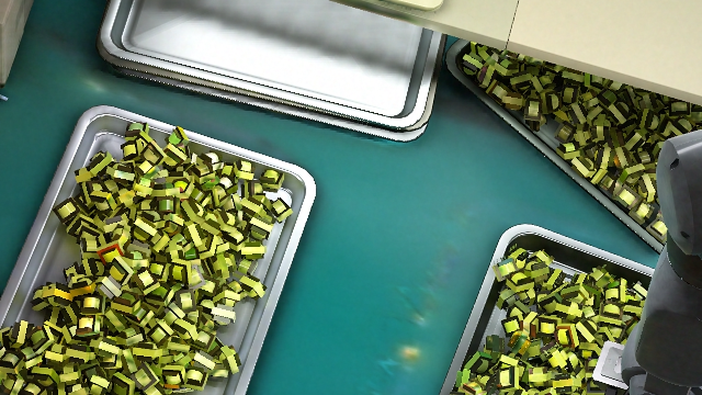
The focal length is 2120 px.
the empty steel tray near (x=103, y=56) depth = 236 centimetres
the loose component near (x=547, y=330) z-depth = 224 centimetres
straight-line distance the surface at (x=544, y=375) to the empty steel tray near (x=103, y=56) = 61 centimetres
